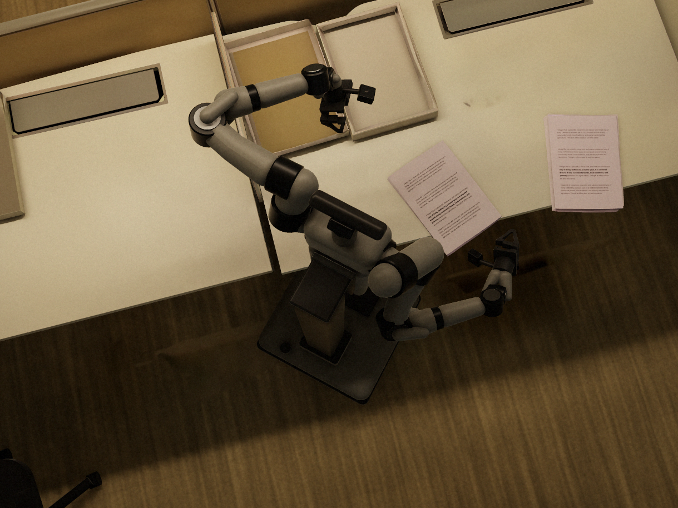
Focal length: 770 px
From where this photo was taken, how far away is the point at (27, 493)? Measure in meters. 2.32 m
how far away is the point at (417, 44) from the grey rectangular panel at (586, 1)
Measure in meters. 0.57 m
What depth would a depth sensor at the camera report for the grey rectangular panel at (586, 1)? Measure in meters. 2.49 m
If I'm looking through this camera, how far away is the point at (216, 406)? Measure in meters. 3.03 m
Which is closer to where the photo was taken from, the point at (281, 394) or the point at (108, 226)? The point at (108, 226)
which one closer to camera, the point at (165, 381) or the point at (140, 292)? The point at (140, 292)
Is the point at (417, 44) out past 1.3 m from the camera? Yes
